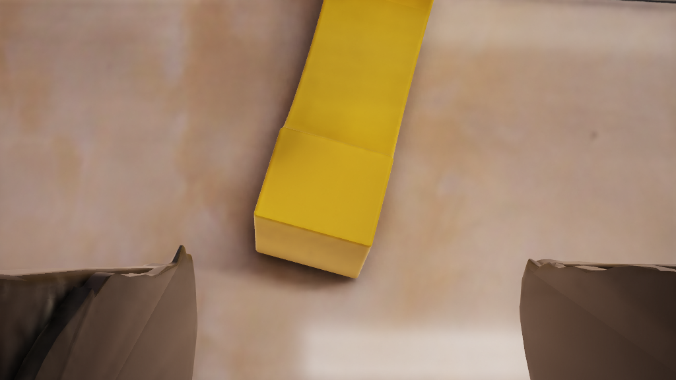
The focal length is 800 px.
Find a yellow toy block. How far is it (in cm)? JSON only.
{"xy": [327, 170], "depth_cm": 15.4}
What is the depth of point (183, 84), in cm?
18.8
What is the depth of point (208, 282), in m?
0.17
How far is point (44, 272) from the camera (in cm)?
6.5
